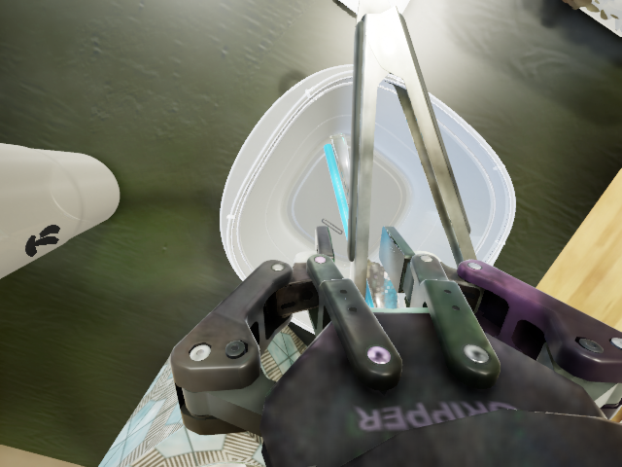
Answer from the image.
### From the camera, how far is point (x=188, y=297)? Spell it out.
twenty-eight centimetres

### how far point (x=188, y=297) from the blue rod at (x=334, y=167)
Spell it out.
eighteen centimetres

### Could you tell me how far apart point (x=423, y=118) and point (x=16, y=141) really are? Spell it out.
thirty-one centimetres

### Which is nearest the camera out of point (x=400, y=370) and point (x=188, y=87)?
point (x=400, y=370)

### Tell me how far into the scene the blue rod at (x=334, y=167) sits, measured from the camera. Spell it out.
twenty-three centimetres

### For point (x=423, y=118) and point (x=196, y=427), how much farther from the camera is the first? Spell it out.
six centimetres

